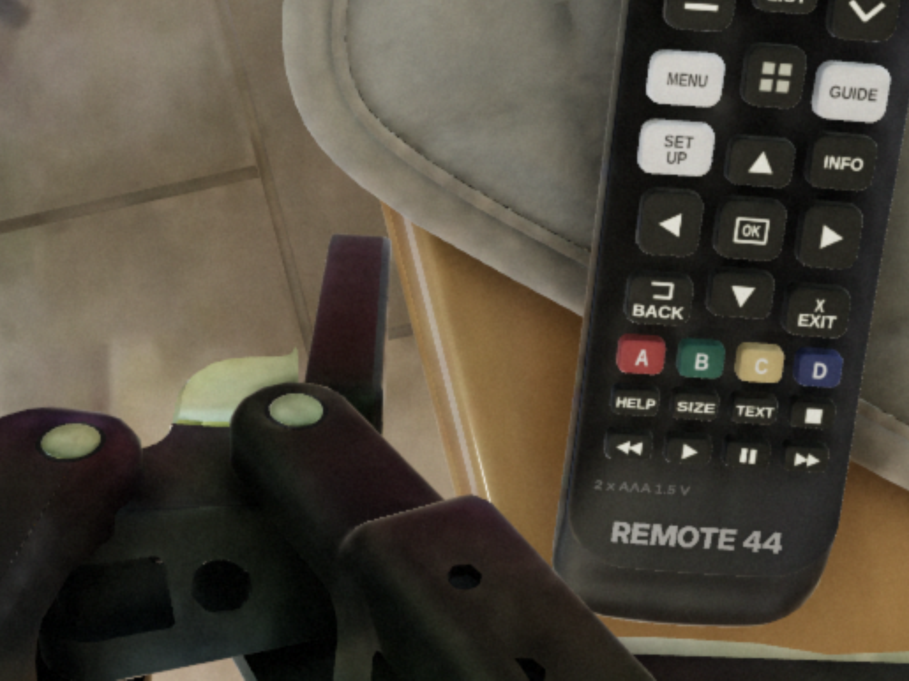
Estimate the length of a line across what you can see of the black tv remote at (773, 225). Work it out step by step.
Actual size ≈ 4.3 cm
Edge pixels: (596, 203), (885, 239)
Apparent size = √((885 - 596)² + (239 - 203)²) = 291 px
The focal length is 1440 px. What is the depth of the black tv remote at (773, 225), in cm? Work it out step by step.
Distance = focal length × actual size / apparent size = 1440 × 4.3 / 291 = 21.3 cm
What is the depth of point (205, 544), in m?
0.119
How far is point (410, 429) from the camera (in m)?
1.188
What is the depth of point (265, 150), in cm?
113.6
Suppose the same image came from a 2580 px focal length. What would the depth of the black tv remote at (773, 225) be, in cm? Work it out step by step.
Distance = focal length × actual size / apparent size = 2580 × 4.3 / 291 = 38.1 cm
